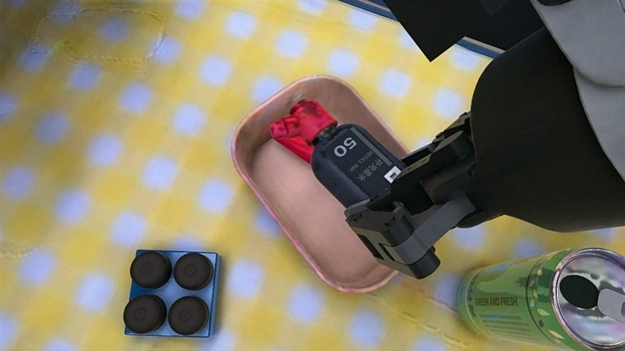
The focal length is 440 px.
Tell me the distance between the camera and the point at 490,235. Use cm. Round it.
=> 39 cm.
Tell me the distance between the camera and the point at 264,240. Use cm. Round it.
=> 38 cm.
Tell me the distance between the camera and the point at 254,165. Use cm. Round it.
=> 39 cm.
